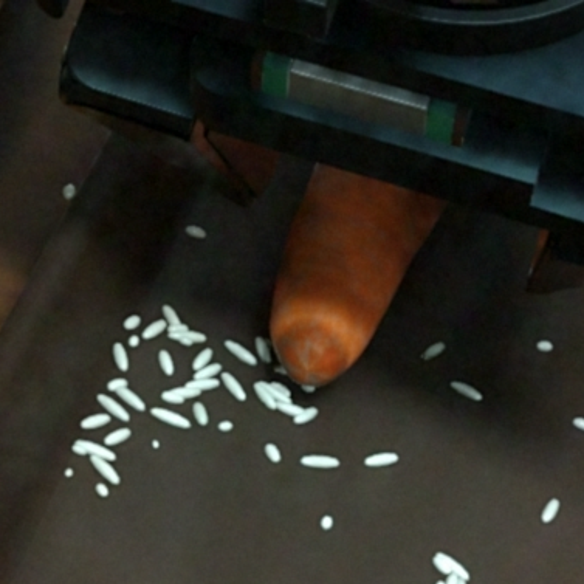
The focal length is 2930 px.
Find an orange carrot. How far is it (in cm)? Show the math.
Location: (335, 226)
Opposite edges: (282, 256), (391, 299)
Span in the image = √((391 - 282)² + (299 - 256)²) = 117 px
True span ≈ 1.9 cm
Distance = focal length × true span / span in the image = 2930 × 1.9 / 117 = 47.6 cm
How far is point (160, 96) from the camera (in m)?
0.40
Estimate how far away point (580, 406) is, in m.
0.48
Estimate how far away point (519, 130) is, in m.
0.39
